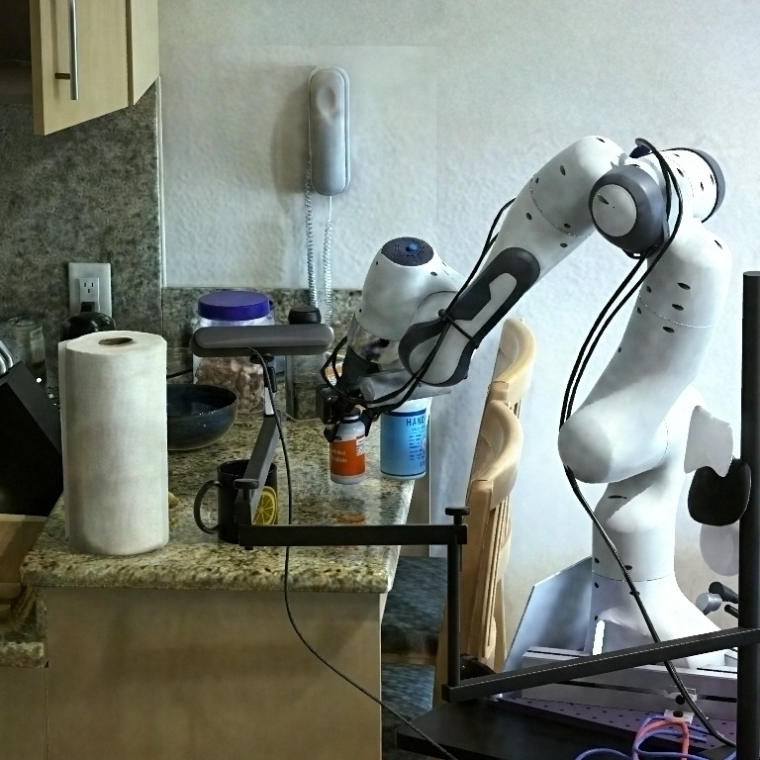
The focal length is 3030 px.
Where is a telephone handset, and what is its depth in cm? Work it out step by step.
Position in the image: (332, 120)
Opposite edges: (327, 68), (327, 195)
Size in the image = 195 - 68 = 127 px
Actual size ≈ 21.4 cm
Depth = focal length * actual size / size in the image = 3030 * 21.4 / 127 = 510.6 cm
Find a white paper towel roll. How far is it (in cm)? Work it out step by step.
Position in the image: (127, 369)
Opposite edges: (111, 330), (115, 556)
Size in the image = sqrt((115 - 111)^2 + (556 - 330)^2) = 226 px
Actual size ≈ 30.6 cm
Depth = focal length * actual size / size in the image = 3030 * 30.6 / 226 = 410.3 cm
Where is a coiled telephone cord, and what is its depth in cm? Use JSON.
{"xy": [309, 236], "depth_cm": 511.4}
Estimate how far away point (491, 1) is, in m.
5.029
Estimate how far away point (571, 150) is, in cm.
395.9
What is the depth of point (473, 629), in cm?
433.9
